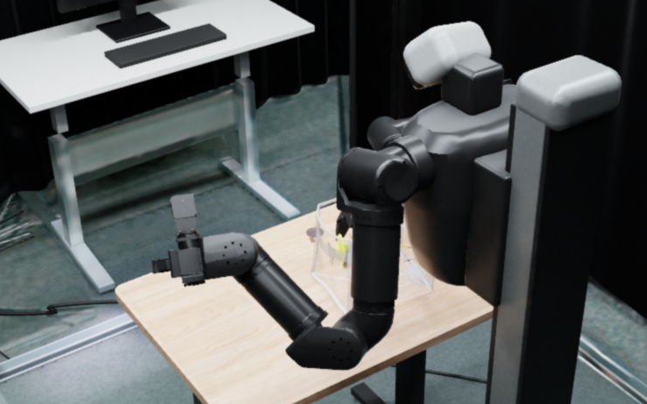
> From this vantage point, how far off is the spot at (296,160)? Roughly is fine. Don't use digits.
fifteen feet
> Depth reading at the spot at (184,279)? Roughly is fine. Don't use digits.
six feet
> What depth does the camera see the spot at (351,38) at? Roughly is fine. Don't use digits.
thirteen feet
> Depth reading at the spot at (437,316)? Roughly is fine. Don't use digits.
eight feet
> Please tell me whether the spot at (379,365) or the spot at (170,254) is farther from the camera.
the spot at (379,365)
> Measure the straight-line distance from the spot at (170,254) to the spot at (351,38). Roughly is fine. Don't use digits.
seven feet
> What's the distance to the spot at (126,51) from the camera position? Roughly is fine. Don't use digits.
twelve feet
